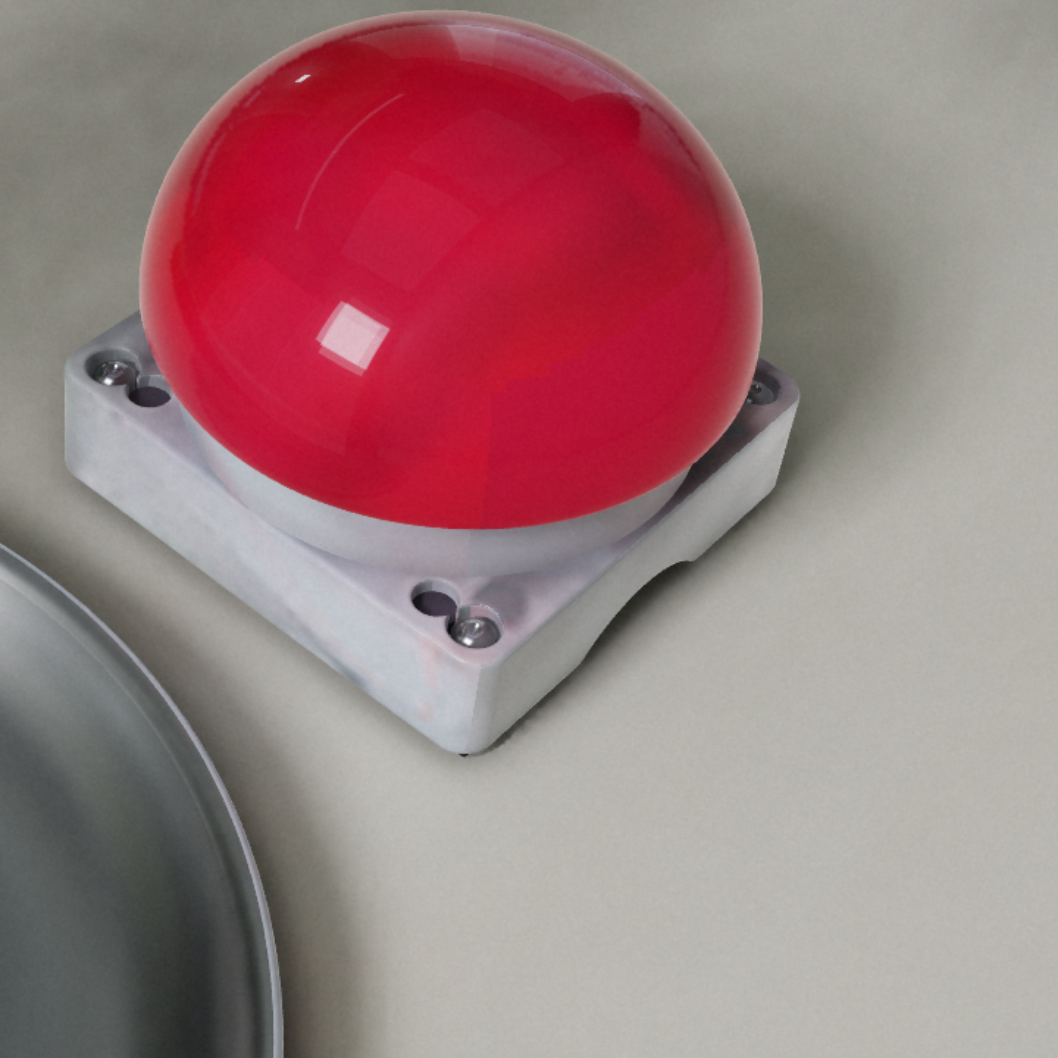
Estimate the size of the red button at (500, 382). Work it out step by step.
Real span ≈ 9.9 cm
Endpoints: (182, 145), (714, 542)
Span in the image = sqrt((714 - 182)^2 + (542 - 145)^2) = 664 px
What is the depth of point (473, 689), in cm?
33.3
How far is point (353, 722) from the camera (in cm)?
34.8
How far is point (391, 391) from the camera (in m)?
0.314
